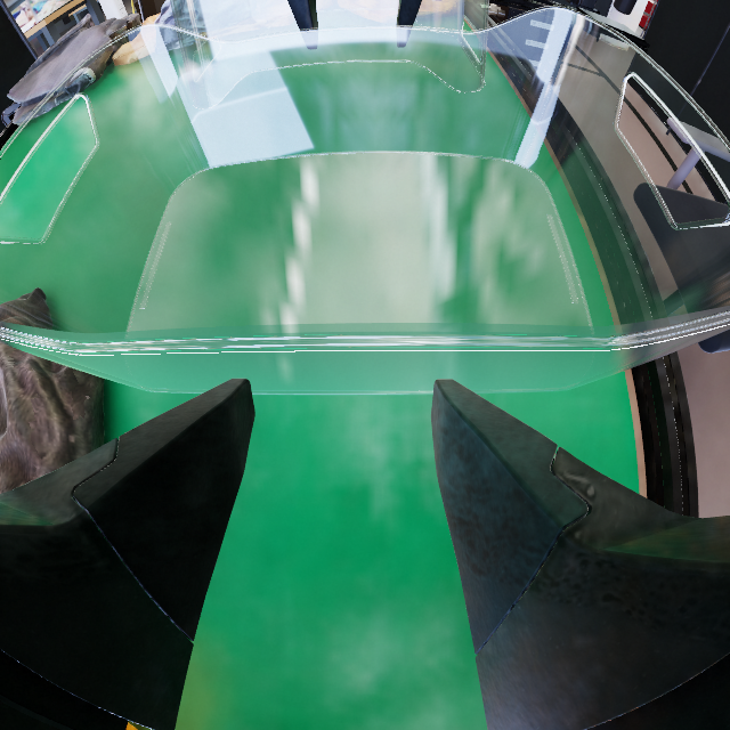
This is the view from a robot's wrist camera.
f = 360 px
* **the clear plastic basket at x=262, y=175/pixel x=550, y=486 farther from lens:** clear plastic basket at x=262, y=175
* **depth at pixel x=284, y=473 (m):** 0.135
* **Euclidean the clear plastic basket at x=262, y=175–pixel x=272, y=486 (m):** 0.168
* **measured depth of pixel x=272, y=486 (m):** 0.134
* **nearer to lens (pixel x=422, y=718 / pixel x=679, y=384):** pixel x=422, y=718
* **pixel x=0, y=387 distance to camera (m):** 0.112
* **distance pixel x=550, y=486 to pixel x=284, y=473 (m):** 0.116
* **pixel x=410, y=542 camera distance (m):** 0.125
